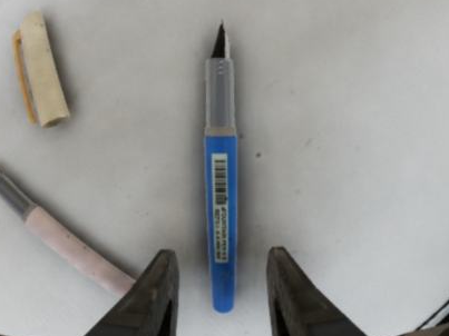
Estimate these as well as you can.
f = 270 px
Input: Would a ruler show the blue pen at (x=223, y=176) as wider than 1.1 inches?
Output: Nope
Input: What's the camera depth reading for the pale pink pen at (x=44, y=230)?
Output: In camera coordinates, the pale pink pen at (x=44, y=230) has a depth of 4.0 inches.
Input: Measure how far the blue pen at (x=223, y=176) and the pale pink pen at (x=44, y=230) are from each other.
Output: The distance from the blue pen at (x=223, y=176) to the pale pink pen at (x=44, y=230) is 3.4 inches.
